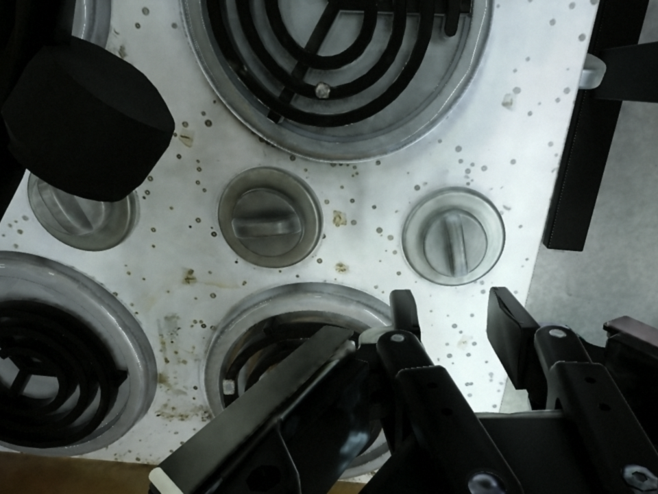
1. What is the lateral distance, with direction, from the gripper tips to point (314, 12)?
Probably 0.053 m left.
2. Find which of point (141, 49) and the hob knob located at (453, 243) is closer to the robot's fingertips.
Should be the hob knob located at (453, 243).
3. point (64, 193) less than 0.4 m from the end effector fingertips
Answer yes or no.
yes
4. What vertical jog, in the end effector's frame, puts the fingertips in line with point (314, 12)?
Just 0.114 m up.
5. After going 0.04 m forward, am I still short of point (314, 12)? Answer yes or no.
yes
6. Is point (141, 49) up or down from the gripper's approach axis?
It's up in the gripper's frame.
